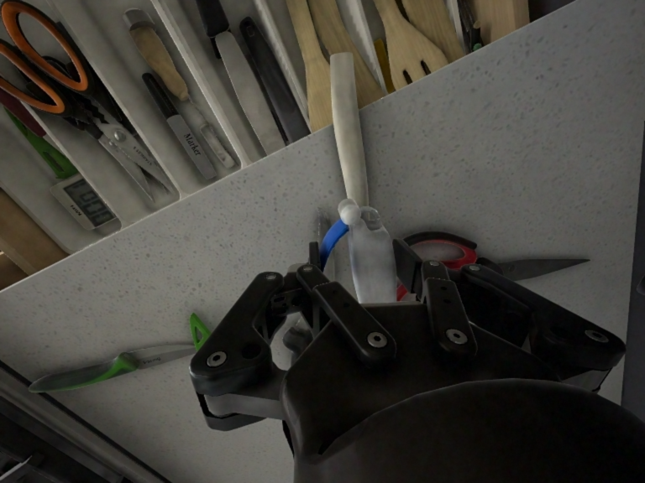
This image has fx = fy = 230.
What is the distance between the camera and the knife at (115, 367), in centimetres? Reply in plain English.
24.5 centimeters or so.
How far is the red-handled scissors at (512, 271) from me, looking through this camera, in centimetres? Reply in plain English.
About 23.9 centimeters.
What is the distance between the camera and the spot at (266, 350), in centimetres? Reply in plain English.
Approximately 7.3 centimeters.
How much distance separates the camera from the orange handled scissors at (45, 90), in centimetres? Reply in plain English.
Estimated at 24.7 centimeters.
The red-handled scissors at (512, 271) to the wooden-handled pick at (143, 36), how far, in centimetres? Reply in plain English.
I'd say 47.5 centimeters.
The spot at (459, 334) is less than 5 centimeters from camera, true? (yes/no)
no
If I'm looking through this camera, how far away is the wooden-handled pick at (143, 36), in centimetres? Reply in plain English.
It's 25.9 centimeters away.
